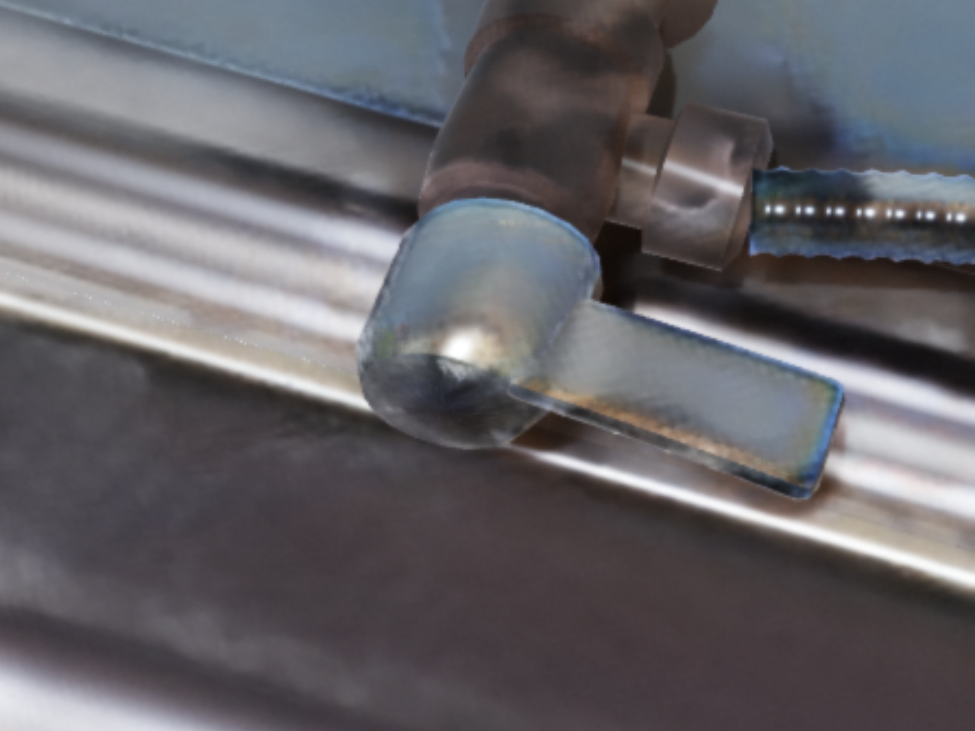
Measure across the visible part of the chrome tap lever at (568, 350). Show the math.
Real size ≈ 6.4 cm
Endpoints: (377, 293), (835, 430)
Size in pixels = √((835 - 377)² + (430 - 293)²) = 478 px
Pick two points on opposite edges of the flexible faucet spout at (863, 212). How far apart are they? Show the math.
Real size ≈ 1.2 cm
Endpoints: (861, 257), (865, 172)
Size in pixels = √((865 - 861)² + (257 - 172)²) = 85 px
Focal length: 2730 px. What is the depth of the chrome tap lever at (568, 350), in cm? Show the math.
Distance from the camera = focal length · real size / size in pixels = 2730 · 6.4 / 478 = 36.6 cm
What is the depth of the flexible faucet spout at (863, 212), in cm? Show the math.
Distance from the camera = focal length · real size / size in pixels = 2730 · 1.2 / 85 = 38.5 cm
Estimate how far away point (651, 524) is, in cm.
44.4
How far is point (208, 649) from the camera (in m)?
0.509
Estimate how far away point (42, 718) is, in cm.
51.6
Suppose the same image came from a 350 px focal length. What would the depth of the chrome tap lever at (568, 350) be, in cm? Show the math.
Distance from the camera = focal length · real size / size in pixels = 350 · 6.4 / 478 = 4.7 cm
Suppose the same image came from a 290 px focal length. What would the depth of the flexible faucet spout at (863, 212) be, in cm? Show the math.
Distance from the camera = focal length · real size / size in pixels = 290 · 1.2 / 85 = 4.1 cm
